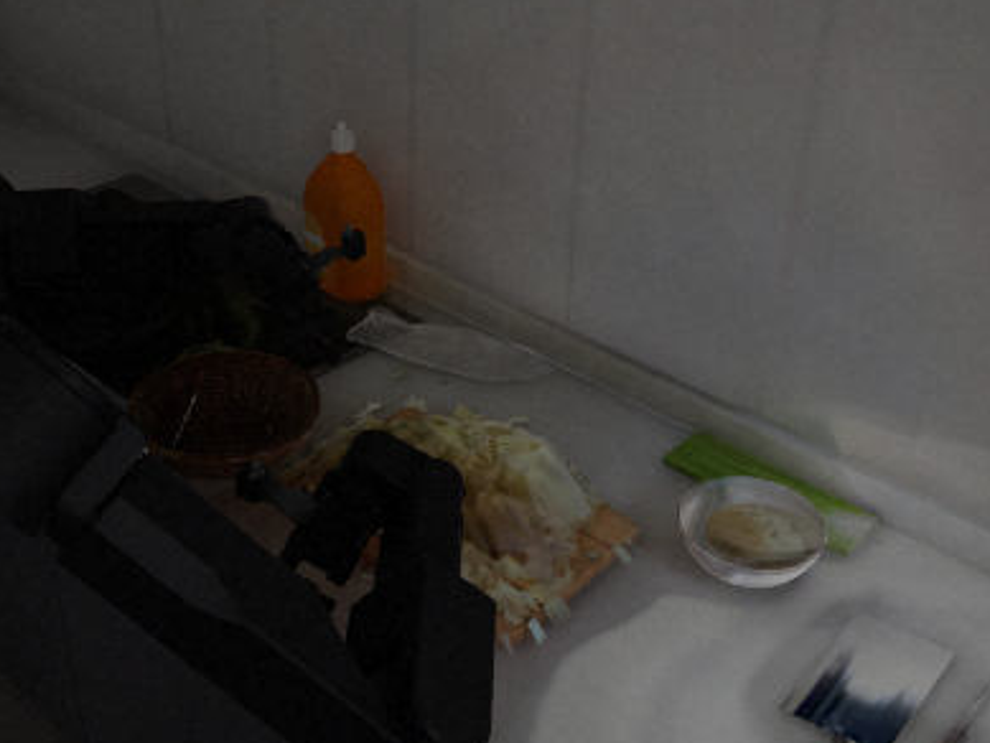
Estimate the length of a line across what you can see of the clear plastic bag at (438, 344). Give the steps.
Actual span ≈ 28.6 cm
Endpoints: (356, 324), (549, 372)
Span in the image = √((549 - 356)² + (372 - 324)²) = 199 px
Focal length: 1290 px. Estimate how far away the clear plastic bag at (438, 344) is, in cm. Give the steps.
Distance from the camera = focal length × actual span / span in the image = 1290 × 28.6 / 199 = 185.4 cm
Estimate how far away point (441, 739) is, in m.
0.907
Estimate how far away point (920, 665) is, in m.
1.283
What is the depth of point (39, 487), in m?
0.845
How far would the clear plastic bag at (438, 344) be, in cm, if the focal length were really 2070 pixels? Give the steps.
Distance from the camera = focal length × actual span / span in the image = 2070 × 28.6 / 199 = 297.5 cm
